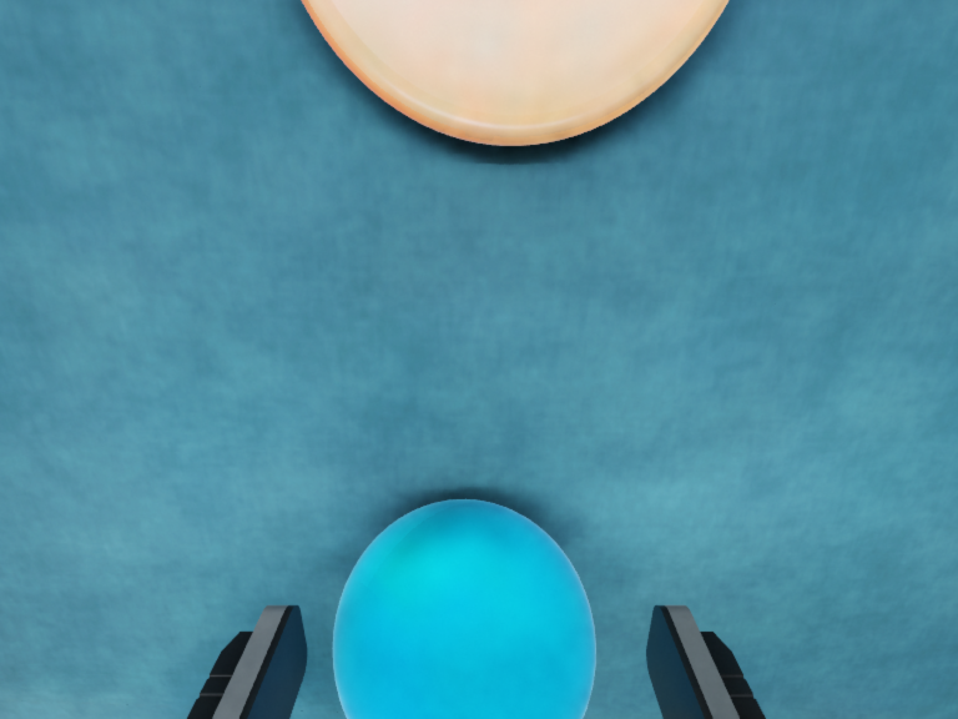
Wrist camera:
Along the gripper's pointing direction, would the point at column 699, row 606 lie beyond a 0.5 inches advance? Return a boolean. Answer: True
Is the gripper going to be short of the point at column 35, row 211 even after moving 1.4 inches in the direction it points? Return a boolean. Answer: False
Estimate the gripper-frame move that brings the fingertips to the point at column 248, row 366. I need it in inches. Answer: Left 2.3 inches / up 2.3 inches / forward 1.0 inches
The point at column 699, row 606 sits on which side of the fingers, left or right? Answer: Right
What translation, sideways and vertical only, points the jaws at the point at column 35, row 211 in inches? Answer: Left 3.9 inches / up 3.8 inches
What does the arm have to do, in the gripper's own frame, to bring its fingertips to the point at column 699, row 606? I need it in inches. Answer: Right 2.9 inches / down 1.2 inches / forward 1.1 inches
